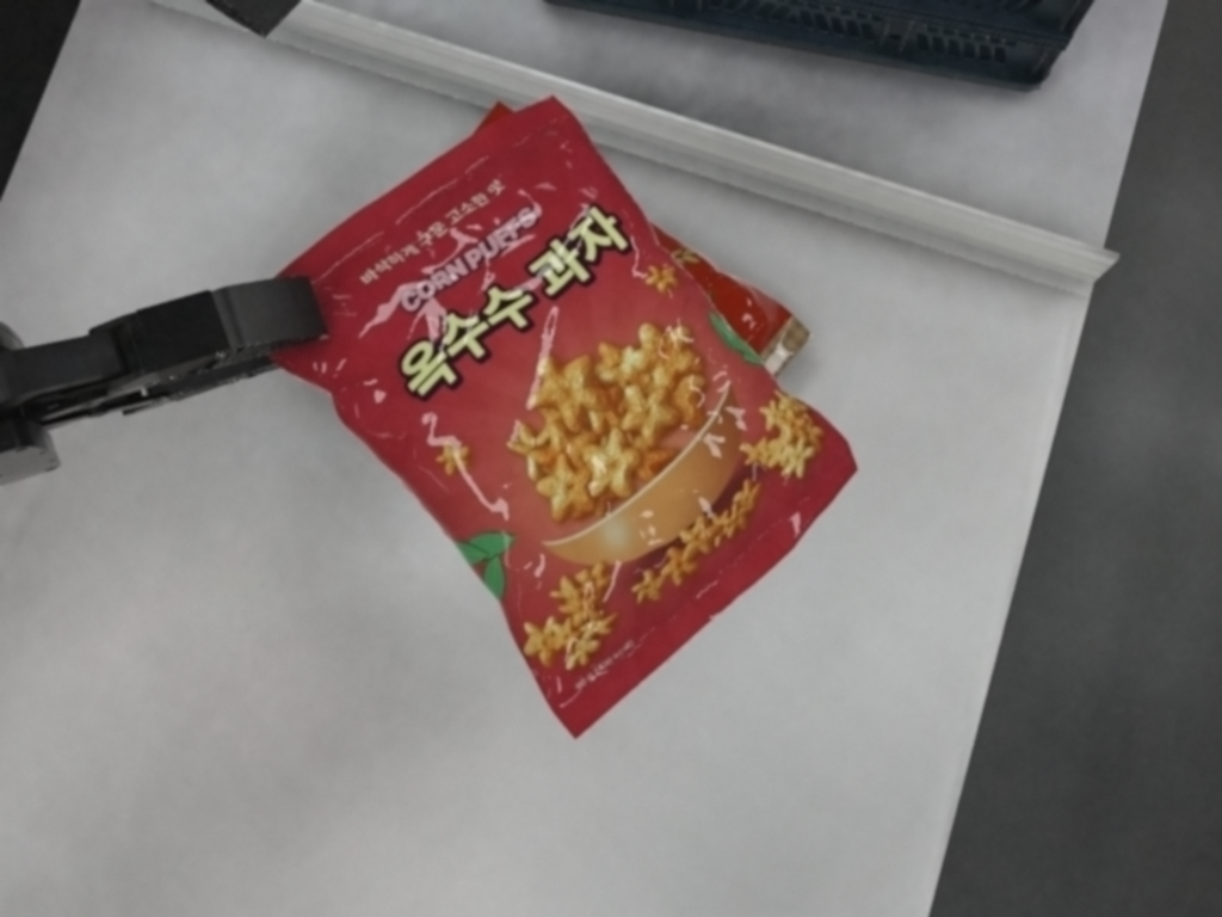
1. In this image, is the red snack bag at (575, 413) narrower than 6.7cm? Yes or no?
No.
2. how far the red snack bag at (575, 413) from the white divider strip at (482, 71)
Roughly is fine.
About 31cm.
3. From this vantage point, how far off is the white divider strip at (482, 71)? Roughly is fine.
About 89cm.
